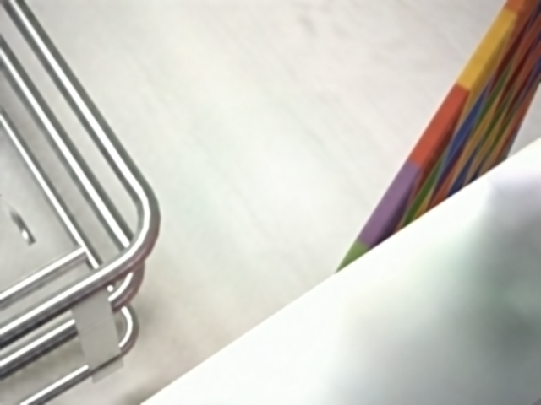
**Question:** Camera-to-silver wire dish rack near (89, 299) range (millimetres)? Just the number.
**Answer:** 688

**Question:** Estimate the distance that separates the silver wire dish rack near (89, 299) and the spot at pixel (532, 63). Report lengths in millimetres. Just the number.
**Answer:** 184

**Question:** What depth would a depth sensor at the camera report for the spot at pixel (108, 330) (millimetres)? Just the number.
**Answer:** 737

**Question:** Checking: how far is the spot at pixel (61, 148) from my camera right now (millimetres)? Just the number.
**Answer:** 751

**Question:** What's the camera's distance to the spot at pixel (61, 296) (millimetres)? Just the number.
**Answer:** 677

